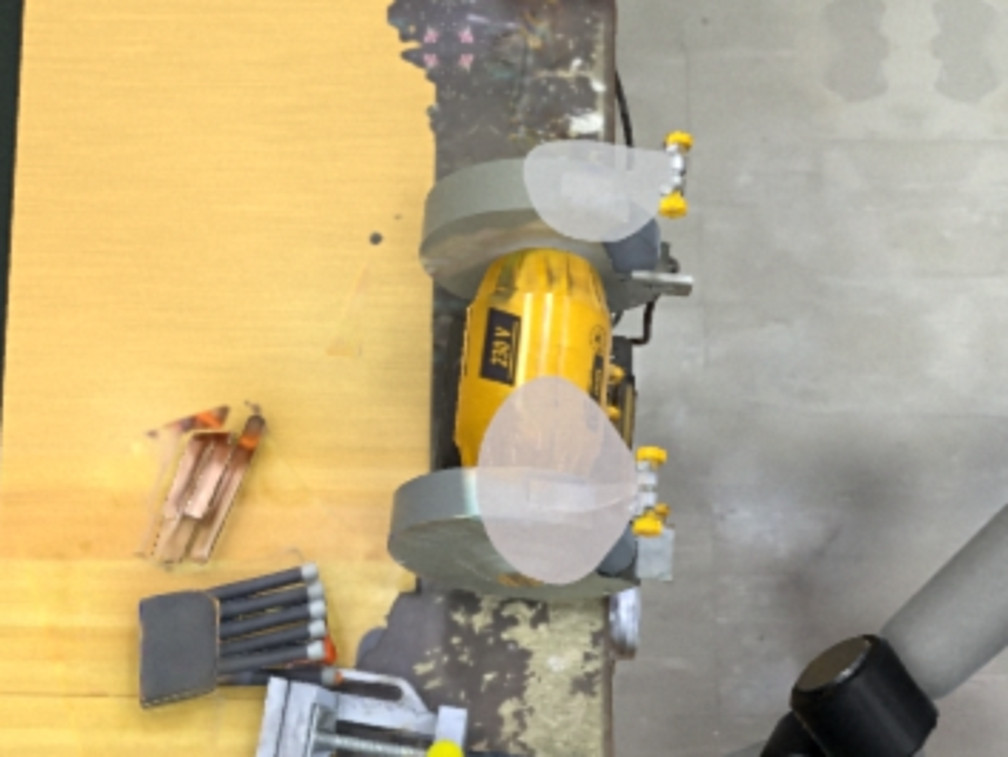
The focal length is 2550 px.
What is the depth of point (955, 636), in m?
1.387
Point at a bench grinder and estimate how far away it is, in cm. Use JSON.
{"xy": [505, 490], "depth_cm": 153.8}
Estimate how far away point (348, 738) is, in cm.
169.8
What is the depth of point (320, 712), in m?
1.717
